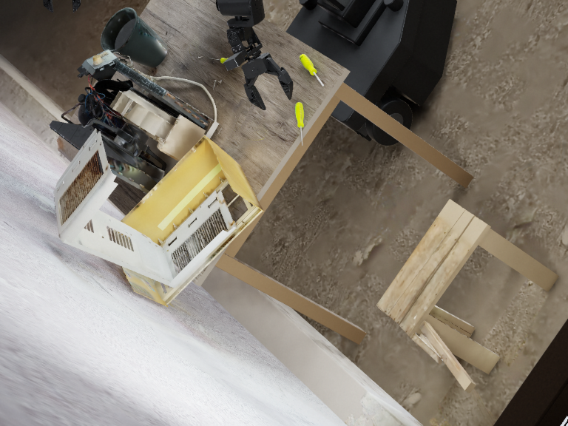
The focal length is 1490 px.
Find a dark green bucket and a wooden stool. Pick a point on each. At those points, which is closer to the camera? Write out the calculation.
Dark green bucket: pixel (115, 33), depth ≈ 515.2 cm
Wooden stool: pixel (452, 248), depth ≈ 441.3 cm
Depths: 441.3 < 515.2
Closer: wooden stool
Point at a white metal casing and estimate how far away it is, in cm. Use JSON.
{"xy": [91, 186], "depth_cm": 424.5}
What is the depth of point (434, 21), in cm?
525.3
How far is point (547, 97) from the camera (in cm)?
494.5
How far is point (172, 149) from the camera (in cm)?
471.7
